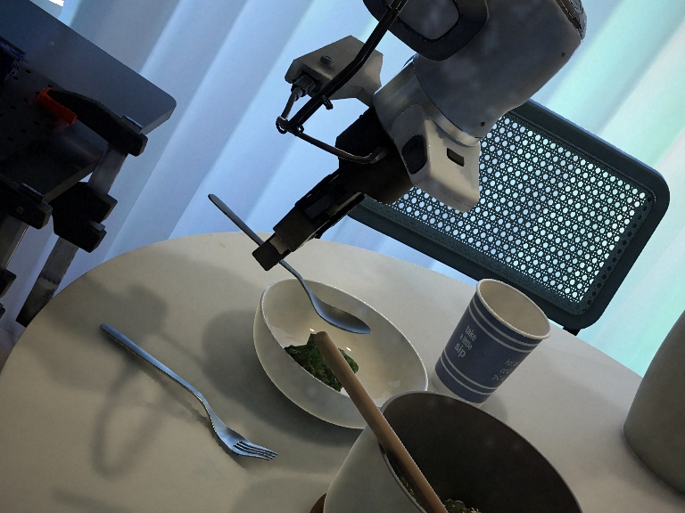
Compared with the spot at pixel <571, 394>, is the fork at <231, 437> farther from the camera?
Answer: no
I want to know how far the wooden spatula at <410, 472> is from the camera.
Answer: approx. 1.16 m
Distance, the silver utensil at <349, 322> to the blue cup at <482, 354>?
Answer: approx. 0.21 m
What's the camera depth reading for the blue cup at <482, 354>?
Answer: approx. 1.48 m
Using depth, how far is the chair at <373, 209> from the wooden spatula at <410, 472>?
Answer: approx. 1.01 m
